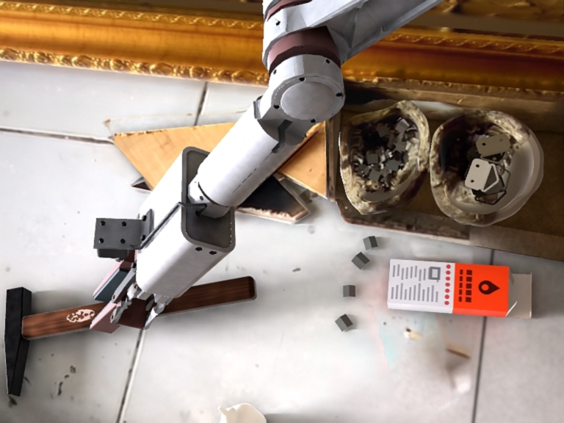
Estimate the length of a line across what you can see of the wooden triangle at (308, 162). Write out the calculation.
True size ~ 3.9 cm
Opposite edges: (285, 163), (325, 162)
Size in pixels = sqrt((325 - 285)**2 + (163 - 162)**2) = 40 px
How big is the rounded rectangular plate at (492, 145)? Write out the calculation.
True size ~ 2.6 cm
Opposite edges: (480, 153), (509, 146)
Size in pixels = sqrt((509 - 480)**2 + (153 - 146)**2) = 30 px
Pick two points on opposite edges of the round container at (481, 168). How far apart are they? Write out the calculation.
True size ~ 9.3 cm
Opposite edges: (429, 168), (543, 168)
Size in pixels = 543 - 429 = 114 px
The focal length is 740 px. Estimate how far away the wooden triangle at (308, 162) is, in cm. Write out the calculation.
Depth = focal length * true size / size in pixels = 740 * 3.9 / 40 = 72.2 cm
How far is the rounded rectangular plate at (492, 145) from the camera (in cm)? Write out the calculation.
Depth = focal length * true size / size in pixels = 740 * 2.6 / 30 = 64.1 cm
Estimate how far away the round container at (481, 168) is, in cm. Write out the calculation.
Depth = focal length * true size / size in pixels = 740 * 9.3 / 114 = 60.4 cm
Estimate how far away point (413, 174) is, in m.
0.665
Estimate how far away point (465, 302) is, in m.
0.619
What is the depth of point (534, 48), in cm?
63.9
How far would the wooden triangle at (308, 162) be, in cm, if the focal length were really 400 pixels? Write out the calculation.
Depth = focal length * true size / size in pixels = 400 * 3.9 / 40 = 39.0 cm
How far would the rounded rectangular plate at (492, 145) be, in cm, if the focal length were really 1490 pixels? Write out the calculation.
Depth = focal length * true size / size in pixels = 1490 * 2.6 / 30 = 129.1 cm
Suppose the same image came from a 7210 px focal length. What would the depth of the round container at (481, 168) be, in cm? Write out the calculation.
Depth = focal length * true size / size in pixels = 7210 * 9.3 / 114 = 588.2 cm
